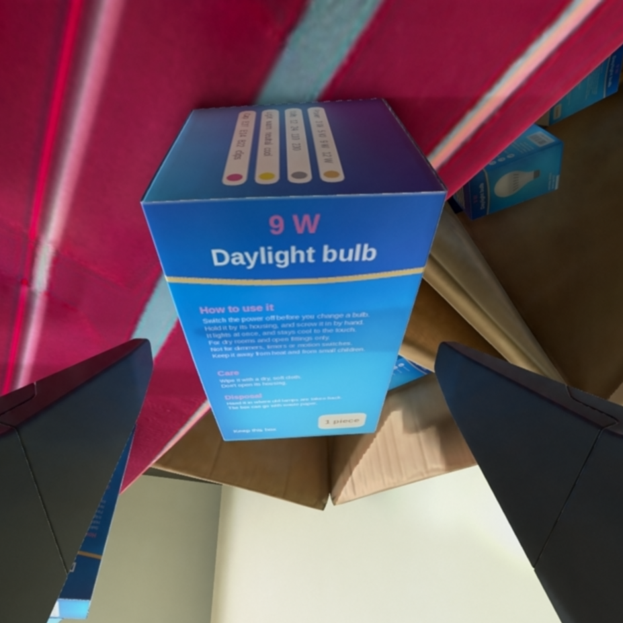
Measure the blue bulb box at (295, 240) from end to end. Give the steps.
True span: about 12.6 cm
Endpoints: (288, 103), (307, 436)
Span in pixels = sqrt((307 - 288)^2 + (436 - 103)^2) = 334 px
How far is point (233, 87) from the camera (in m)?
0.126
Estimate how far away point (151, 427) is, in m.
0.295
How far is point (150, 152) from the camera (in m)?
0.141
